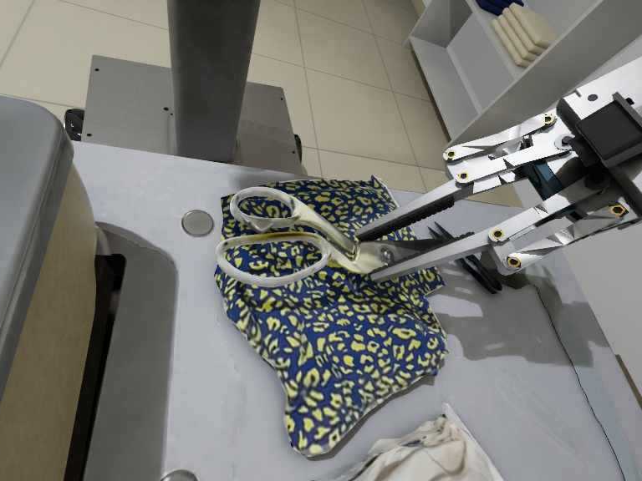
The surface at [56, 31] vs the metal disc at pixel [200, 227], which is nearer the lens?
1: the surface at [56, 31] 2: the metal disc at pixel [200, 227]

2

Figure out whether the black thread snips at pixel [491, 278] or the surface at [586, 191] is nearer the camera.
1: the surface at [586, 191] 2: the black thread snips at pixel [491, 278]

1

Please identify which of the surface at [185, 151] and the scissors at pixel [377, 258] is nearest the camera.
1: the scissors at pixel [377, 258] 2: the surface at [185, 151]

1

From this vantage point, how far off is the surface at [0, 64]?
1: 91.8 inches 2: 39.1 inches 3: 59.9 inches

2

